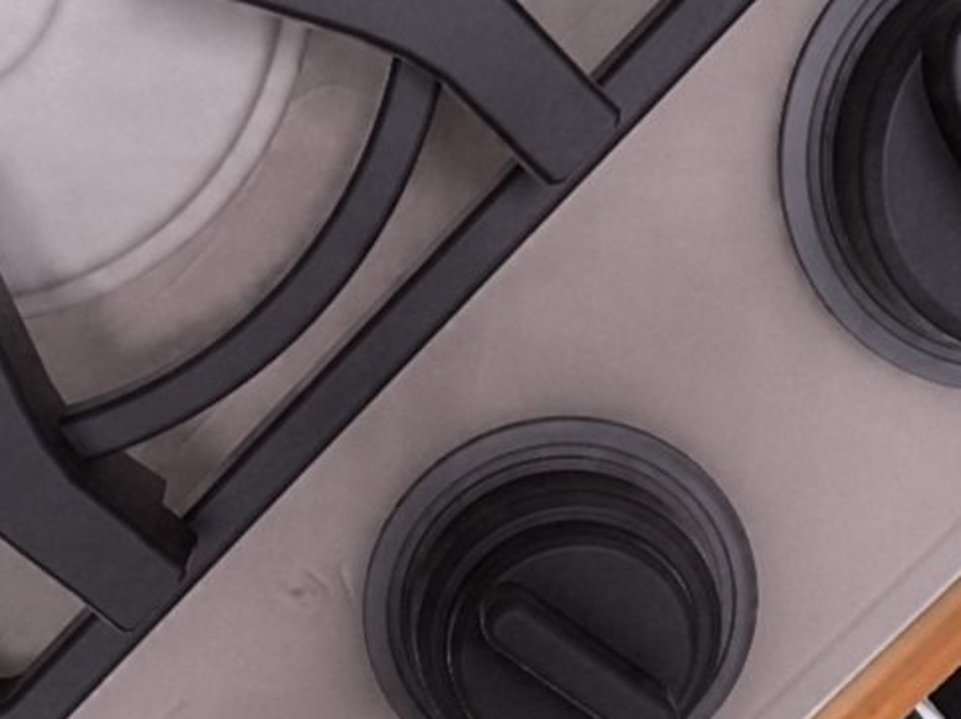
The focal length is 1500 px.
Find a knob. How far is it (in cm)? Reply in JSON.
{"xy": [504, 559], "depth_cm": 18.0}
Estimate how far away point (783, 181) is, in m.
0.184
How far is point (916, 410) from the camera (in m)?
0.196
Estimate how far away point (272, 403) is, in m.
0.189
